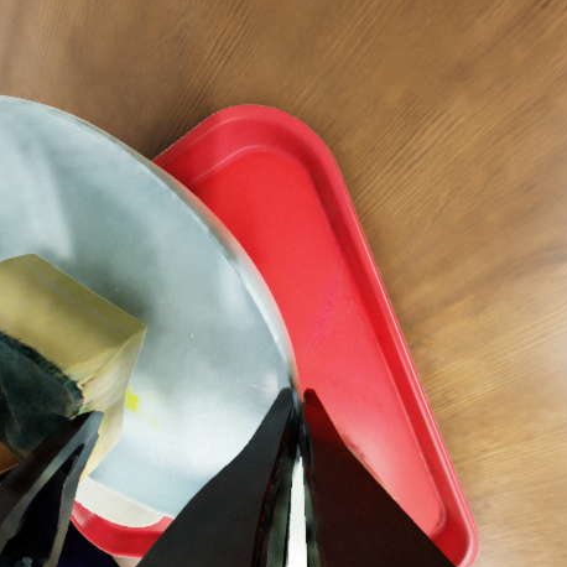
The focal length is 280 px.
- What's the camera's distance to point (500, 237) (millimeters)? Return JSON.
- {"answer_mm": 123}
- What's the range from the camera to point (155, 467) (millimeters)? Return JSON.
- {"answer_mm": 162}
- Which of point (64, 442) and point (191, 3) is the camera farther from? Return JSON.
- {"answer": "point (191, 3)"}
- distance from camera to point (183, 168) (millimeters)? Return JSON.
- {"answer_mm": 161}
